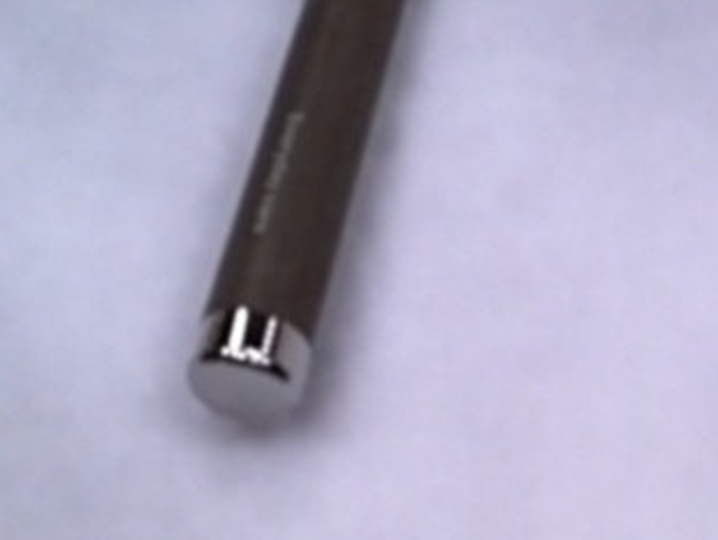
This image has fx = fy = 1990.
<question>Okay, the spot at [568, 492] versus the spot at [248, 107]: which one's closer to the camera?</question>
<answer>The closer one is the spot at [568, 492].</answer>
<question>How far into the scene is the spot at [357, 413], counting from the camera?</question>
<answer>About 33.0 cm.</answer>
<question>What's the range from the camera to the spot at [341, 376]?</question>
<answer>Close to 33.4 cm.</answer>
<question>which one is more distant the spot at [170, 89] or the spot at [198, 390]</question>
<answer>The spot at [170, 89] is farther.</answer>
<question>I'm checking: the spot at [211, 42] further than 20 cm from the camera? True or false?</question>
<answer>True</answer>
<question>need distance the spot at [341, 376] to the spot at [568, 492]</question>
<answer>Somewhere around 4.3 cm.</answer>
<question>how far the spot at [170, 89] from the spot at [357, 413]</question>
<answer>Roughly 7.9 cm.</answer>
